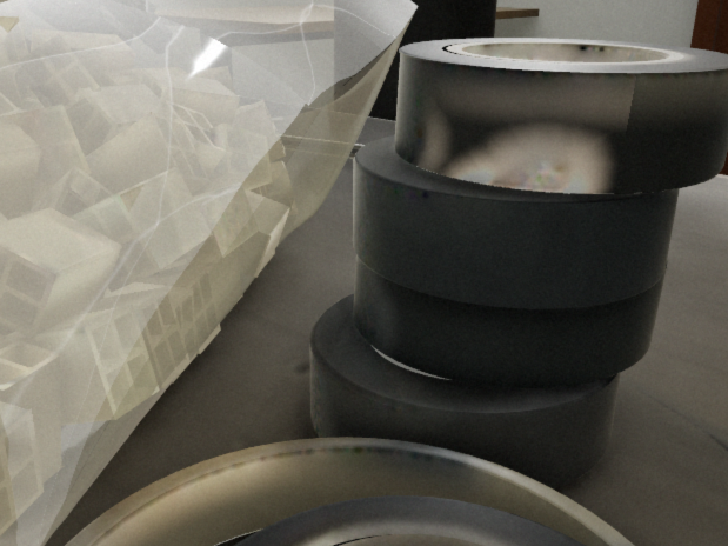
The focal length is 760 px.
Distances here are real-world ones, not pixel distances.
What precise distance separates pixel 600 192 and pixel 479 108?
2.3 centimetres

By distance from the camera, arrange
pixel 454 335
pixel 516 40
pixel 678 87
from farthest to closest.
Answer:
1. pixel 516 40
2. pixel 454 335
3. pixel 678 87

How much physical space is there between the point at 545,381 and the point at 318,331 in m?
0.05

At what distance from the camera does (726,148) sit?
0.13 metres

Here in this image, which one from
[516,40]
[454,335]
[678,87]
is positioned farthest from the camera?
[516,40]

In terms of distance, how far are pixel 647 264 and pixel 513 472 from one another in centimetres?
4.2

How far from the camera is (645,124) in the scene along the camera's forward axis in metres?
0.11

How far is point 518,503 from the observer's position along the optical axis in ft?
0.38

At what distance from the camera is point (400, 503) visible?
0.11 metres

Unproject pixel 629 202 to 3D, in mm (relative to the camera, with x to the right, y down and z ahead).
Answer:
(42, -11, 119)

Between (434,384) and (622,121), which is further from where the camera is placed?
(434,384)

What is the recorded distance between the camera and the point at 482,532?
10.1cm

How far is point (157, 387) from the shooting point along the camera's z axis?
14.4cm

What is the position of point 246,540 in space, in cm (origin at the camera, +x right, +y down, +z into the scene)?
(-1.5, 3.5, 9.9)

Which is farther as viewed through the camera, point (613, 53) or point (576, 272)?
point (613, 53)

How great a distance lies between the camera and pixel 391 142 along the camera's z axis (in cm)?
15.4

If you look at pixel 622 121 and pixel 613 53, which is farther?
pixel 613 53

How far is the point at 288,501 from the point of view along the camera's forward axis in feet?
0.41

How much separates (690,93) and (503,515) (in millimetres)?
68

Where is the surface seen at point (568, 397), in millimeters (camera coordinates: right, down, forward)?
(36, 22, 134)

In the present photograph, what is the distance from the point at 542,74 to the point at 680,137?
0.95 inches

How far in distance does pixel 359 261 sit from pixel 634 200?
55mm

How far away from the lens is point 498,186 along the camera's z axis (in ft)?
0.40
